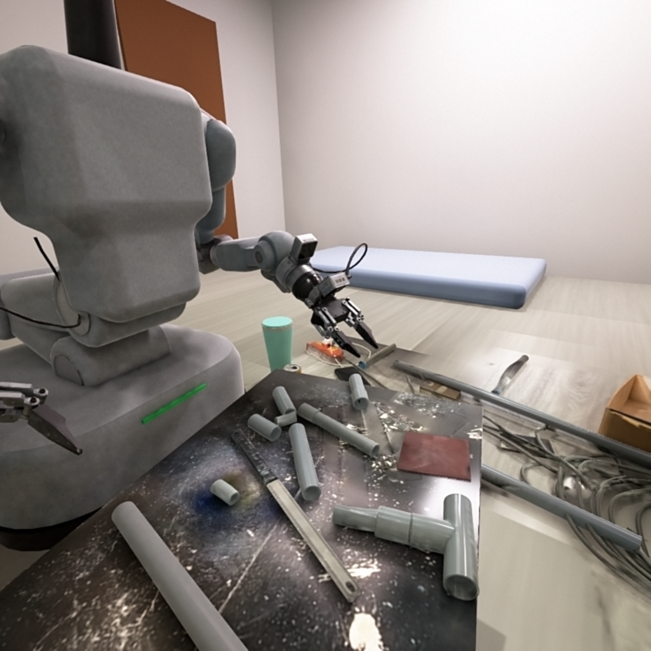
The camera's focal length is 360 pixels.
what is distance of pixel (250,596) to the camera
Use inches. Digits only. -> 14.2
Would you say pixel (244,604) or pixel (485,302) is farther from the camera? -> pixel (485,302)
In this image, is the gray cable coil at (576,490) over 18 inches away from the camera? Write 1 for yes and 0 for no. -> 1
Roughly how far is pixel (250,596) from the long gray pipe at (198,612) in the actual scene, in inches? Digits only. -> 2.2
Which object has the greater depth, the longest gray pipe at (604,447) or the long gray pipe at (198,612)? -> longest gray pipe
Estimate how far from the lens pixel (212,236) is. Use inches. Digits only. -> 38.9
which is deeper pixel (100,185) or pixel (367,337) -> pixel (367,337)
